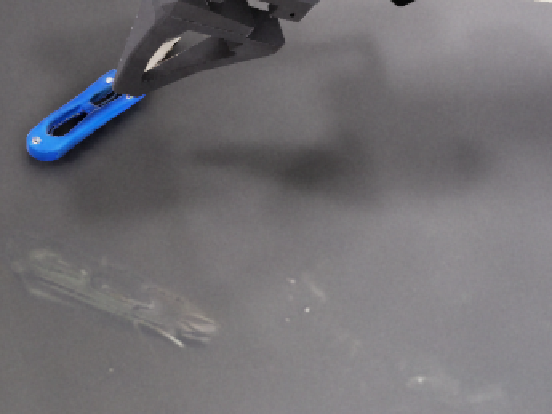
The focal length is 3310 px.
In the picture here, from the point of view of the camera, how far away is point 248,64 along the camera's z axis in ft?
5.074

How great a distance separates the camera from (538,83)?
5.085 ft

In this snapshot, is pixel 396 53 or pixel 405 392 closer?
pixel 405 392

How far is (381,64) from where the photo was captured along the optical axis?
1.551m

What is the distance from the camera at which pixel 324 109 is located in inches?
60.38

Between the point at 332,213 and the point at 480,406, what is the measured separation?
0.393 feet

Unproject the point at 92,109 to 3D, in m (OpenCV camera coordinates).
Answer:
(-0.085, -0.045, 1.519)

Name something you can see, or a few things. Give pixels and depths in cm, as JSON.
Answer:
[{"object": "blue thread snips", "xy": [39, 138], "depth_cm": 150.2}]

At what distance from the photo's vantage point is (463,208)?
1505 millimetres

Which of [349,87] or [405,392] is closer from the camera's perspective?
[405,392]

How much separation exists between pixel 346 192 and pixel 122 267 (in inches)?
4.36

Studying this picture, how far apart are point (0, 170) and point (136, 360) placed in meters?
0.120

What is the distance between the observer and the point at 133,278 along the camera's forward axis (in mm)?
1472

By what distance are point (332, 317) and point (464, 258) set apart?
69 millimetres

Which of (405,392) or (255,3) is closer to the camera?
(405,392)

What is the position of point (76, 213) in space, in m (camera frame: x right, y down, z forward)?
(-0.090, 0.003, 1.491)

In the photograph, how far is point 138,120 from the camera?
1.524 meters

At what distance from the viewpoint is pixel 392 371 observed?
4.760 feet
